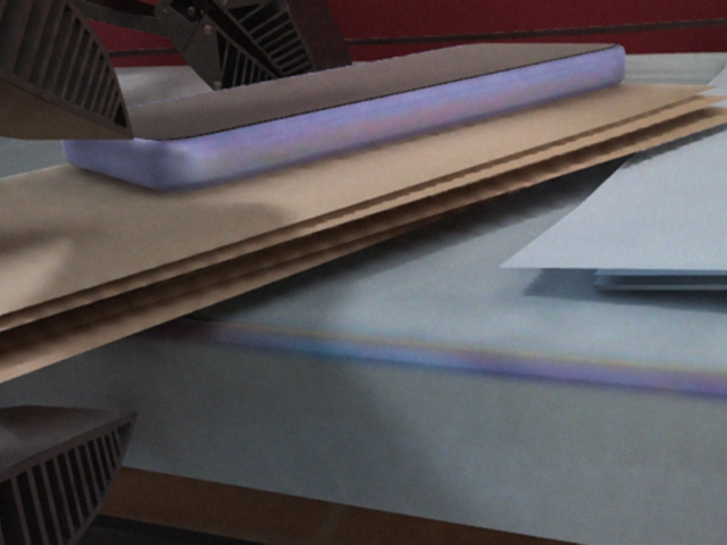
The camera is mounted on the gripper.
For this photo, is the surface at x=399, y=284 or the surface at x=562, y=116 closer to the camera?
The surface at x=399, y=284.
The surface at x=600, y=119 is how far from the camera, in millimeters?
~249 millimeters.
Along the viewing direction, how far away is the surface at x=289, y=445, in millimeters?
~189 millimeters.
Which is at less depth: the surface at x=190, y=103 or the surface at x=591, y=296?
The surface at x=591, y=296.
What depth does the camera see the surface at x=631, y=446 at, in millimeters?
~157 millimeters.
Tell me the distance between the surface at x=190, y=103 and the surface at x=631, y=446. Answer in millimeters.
~164 millimeters.
